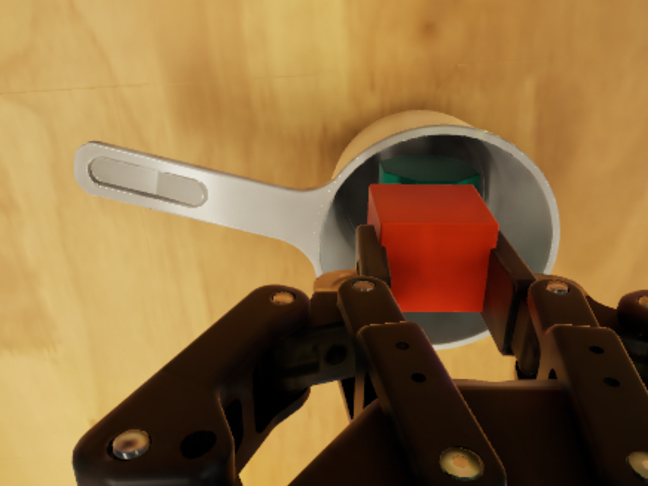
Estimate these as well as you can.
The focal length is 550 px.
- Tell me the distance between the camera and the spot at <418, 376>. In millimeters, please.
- 91 millimeters
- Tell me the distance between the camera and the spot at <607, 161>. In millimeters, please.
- 240 millimeters
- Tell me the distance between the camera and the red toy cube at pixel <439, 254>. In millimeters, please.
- 152 millimeters
